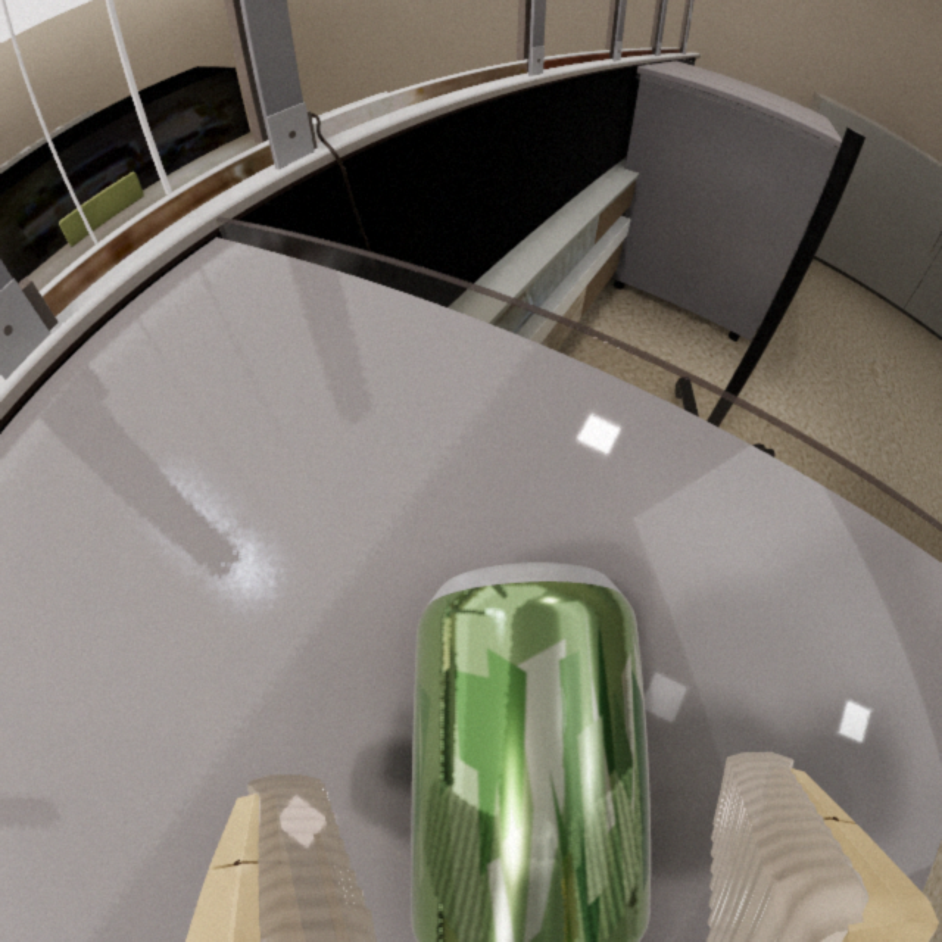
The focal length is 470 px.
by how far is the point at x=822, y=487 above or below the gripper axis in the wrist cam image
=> up 0.093 m
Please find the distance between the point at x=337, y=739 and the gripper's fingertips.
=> approximately 0.071 m
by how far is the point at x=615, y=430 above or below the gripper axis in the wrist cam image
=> up 0.123 m
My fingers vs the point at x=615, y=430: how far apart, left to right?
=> right 0.053 m
